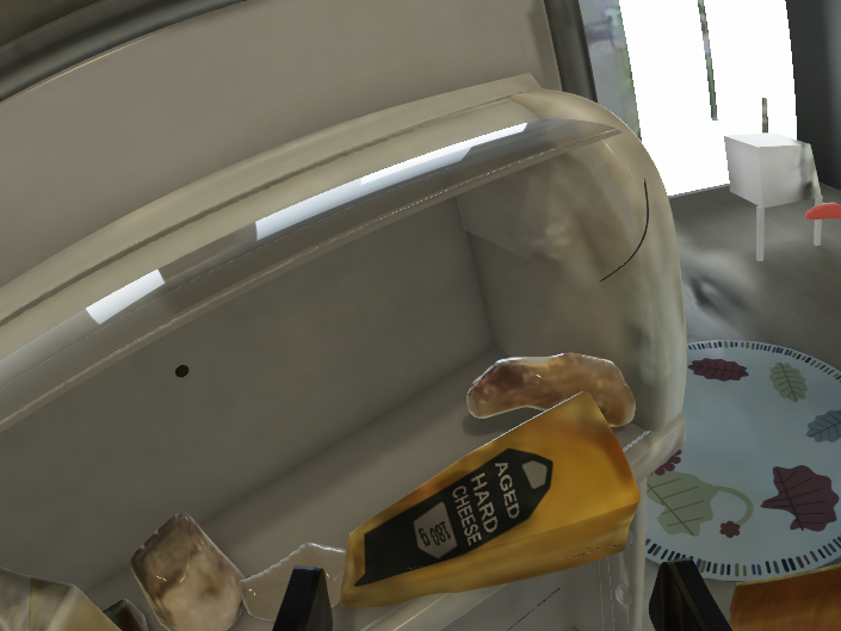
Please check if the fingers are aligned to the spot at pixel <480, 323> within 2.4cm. yes
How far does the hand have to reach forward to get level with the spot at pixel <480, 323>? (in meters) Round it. Around 0.20m to go.
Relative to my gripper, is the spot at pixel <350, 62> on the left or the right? The spot at pixel <350, 62>? left.
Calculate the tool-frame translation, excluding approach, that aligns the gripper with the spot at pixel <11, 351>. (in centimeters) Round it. Move the gripper 14cm to the left and 6cm up.
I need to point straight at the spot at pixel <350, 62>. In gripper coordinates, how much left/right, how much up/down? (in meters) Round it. Shift 0.05m to the left and 0.14m up.
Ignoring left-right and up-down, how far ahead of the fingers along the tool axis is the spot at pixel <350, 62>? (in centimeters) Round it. Around 9cm forward.
